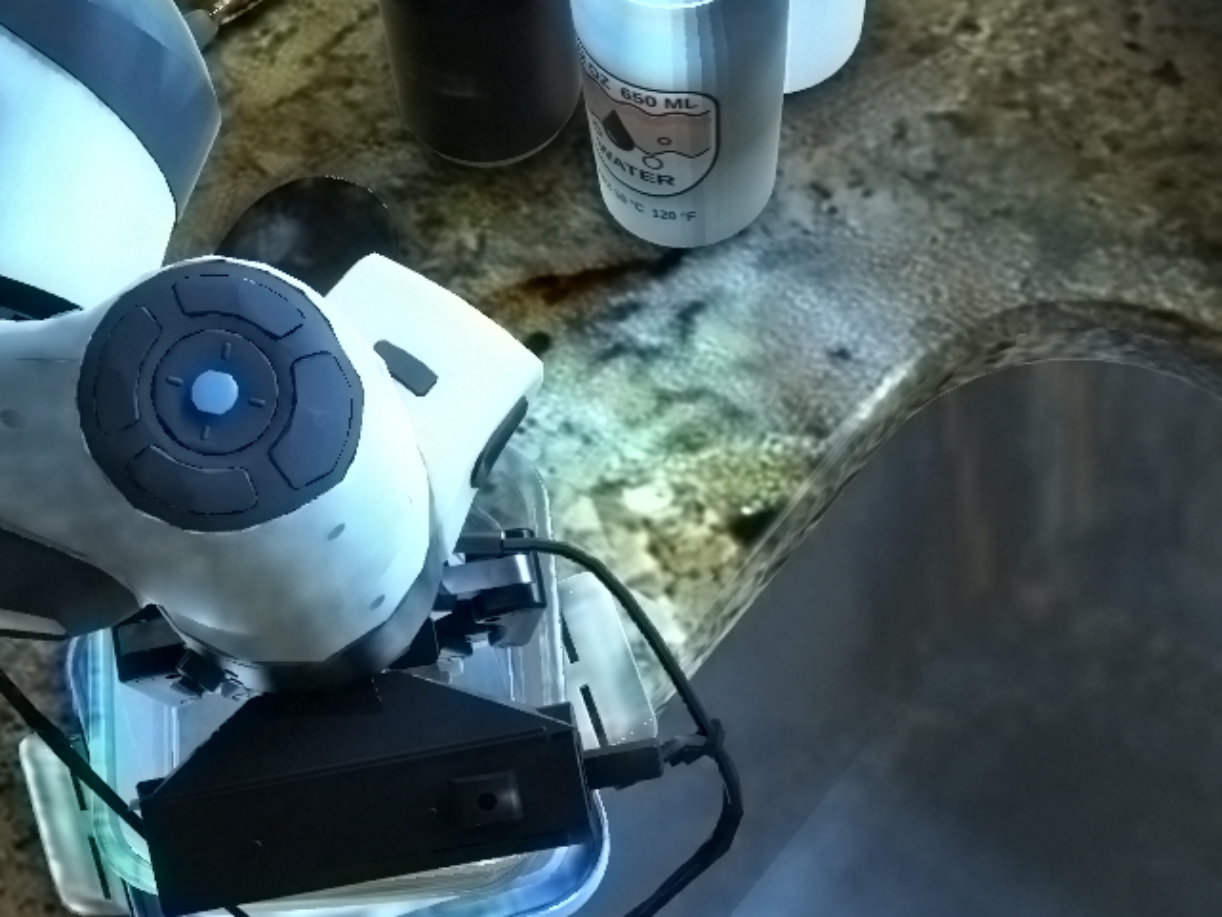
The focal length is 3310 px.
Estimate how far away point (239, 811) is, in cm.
97.6
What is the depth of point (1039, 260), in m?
1.22
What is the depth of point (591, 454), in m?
1.22
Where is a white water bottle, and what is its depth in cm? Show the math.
Location: (647, 77)
Endpoints: (580, 67), (785, 67)
Size in pixels = 785 - 580 = 205 px
Physical size ≈ 7.2 cm
Distance = focal length * physical size / size in pixels = 3310 * 7.2 / 205 = 116.3 cm
